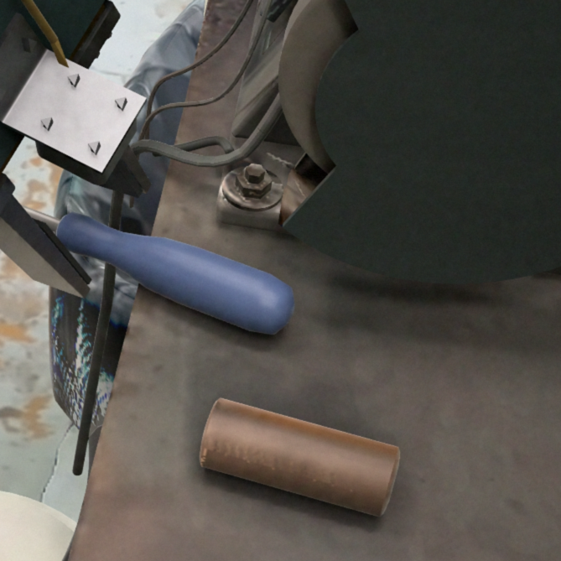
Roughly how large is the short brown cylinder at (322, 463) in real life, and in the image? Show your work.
Actual size ≈ 6.0 cm
Edges: (203, 430), (393, 483)
Size in pixels = sqrt((393 - 203)^2 + (483 - 430)^2) = 197 px
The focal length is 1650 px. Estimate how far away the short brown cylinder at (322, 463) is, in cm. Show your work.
Depth = focal length * actual size / size in pixels = 1650 * 6.0 / 197 = 50.3 cm
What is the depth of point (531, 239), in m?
0.520
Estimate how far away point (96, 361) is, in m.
0.716
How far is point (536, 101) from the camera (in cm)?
48.0
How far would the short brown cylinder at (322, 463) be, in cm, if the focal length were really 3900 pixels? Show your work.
Depth = focal length * actual size / size in pixels = 3900 * 6.0 / 197 = 118.8 cm
